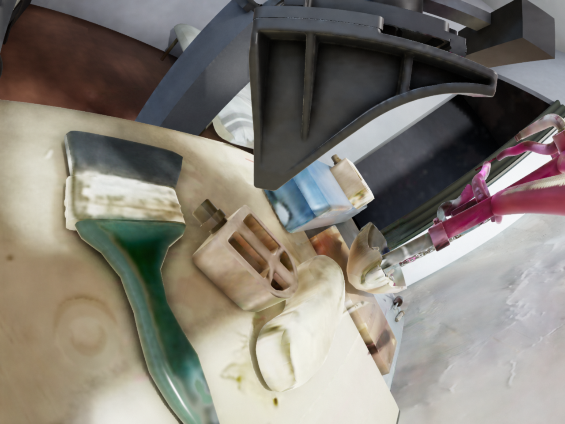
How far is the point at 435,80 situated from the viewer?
0.266 ft

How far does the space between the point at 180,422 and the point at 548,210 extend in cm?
30.1

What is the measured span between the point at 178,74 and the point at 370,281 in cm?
63.5

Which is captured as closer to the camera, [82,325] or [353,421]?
[82,325]

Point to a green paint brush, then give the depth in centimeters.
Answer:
(142, 213), 14.2 centimeters

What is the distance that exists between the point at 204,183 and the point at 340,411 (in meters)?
0.271

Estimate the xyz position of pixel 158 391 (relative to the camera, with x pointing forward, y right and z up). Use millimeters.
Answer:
(99, -68, -98)

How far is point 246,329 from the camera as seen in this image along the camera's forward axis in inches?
6.97

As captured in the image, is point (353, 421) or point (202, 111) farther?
point (202, 111)

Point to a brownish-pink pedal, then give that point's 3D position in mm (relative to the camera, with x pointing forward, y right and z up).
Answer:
(227, 249), at (161, -37, -25)

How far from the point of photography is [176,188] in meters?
0.203

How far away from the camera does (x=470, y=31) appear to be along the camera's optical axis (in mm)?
104

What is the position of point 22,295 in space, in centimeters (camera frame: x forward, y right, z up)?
(6.8, -12.7, -4.1)

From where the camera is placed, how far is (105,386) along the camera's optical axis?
7.9cm

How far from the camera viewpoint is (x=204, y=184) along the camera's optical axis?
0.236 meters

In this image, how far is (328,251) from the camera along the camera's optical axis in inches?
14.05

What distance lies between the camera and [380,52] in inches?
3.24

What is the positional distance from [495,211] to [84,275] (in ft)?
1.329

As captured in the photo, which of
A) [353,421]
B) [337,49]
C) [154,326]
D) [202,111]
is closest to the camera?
[337,49]
